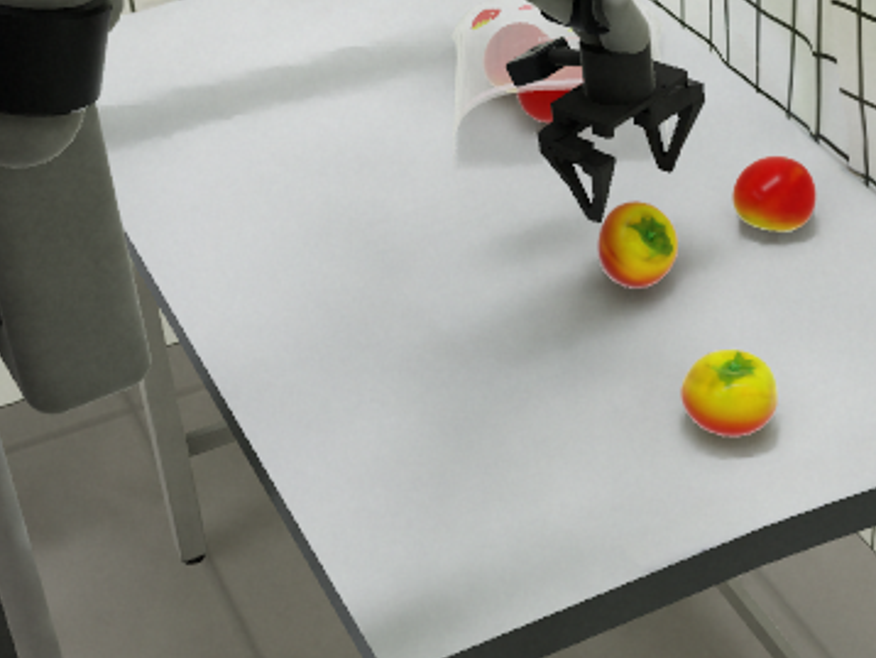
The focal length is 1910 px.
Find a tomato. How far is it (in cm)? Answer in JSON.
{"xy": [708, 390], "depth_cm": 144.3}
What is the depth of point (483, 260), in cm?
166.3
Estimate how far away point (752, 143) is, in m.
1.791
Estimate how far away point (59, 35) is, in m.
1.056
